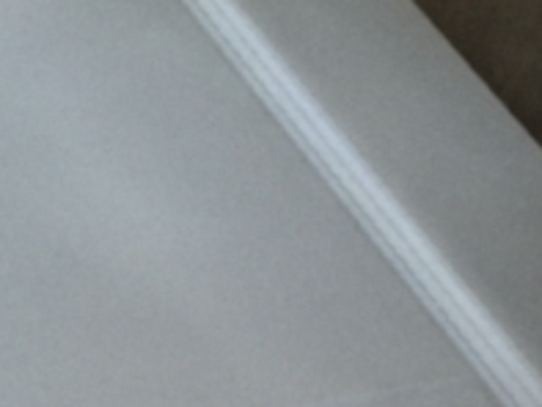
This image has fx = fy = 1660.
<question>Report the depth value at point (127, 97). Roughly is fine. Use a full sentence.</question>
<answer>The depth of point (127, 97) is 47 centimetres.</answer>
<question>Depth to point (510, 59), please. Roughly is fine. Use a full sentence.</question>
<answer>The picture puts point (510, 59) at a depth of 81 centimetres.</answer>
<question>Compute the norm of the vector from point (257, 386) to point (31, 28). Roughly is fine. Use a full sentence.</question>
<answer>Point (257, 386) and point (31, 28) are 13 centimetres apart.</answer>
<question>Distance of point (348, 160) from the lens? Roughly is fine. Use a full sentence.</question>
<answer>The camera is separated from point (348, 160) by 57 centimetres.</answer>
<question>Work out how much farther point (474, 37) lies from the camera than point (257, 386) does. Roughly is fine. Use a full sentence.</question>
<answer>The difference in camera distance, point (474, 37) minus point (257, 386), is 41 centimetres.</answer>
